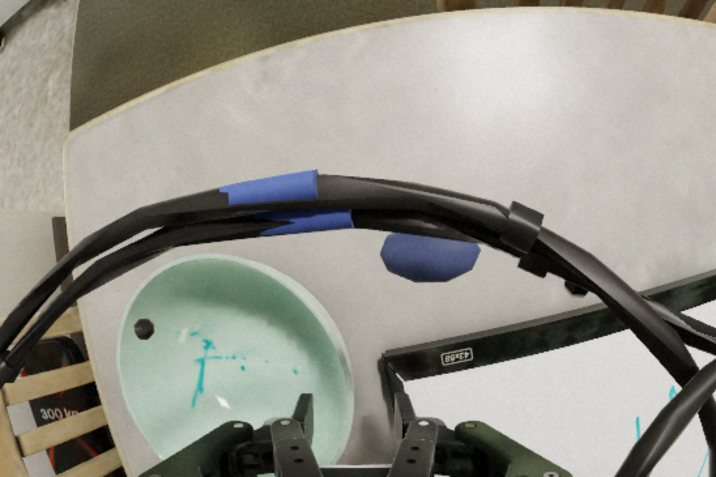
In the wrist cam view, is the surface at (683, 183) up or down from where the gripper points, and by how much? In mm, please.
up: 140mm
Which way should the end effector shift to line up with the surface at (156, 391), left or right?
left
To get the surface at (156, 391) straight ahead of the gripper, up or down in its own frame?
down
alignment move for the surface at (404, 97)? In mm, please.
right: 34mm; up: 188mm
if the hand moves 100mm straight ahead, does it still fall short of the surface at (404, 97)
no
